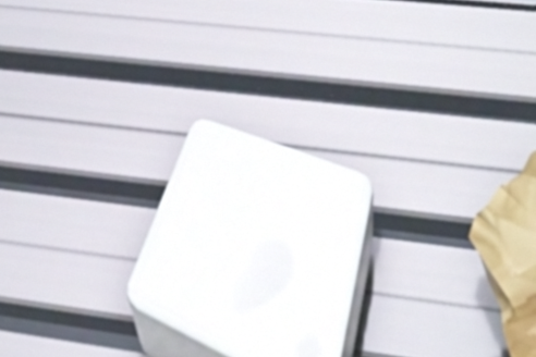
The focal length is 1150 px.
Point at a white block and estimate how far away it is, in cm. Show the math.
Location: (255, 237)
Endpoints: (144, 243), (359, 316)
Span in pixels = √((359 − 144)² + (316 − 243)²) = 227 px
Real span ≈ 5.2 cm
Distance from the camera = focal length × real span ÷ span in pixels = 1150 × 5.2 ÷ 227 = 26.3 cm
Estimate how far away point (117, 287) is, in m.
0.290
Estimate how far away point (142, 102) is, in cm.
32.9
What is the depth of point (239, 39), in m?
0.341
